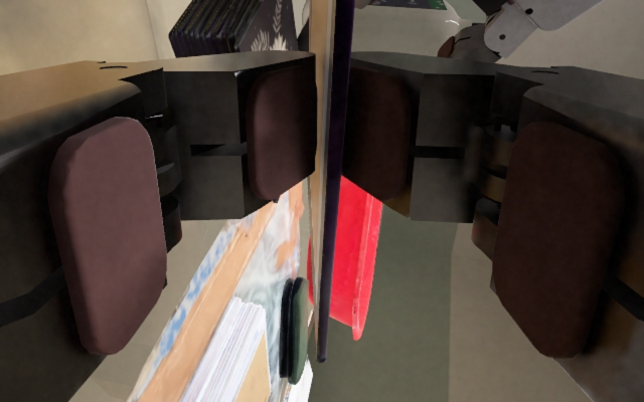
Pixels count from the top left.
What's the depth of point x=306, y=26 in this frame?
42.5 centimeters

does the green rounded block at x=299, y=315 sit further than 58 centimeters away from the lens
yes

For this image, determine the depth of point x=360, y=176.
12.1 centimeters

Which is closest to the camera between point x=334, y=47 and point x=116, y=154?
point x=116, y=154

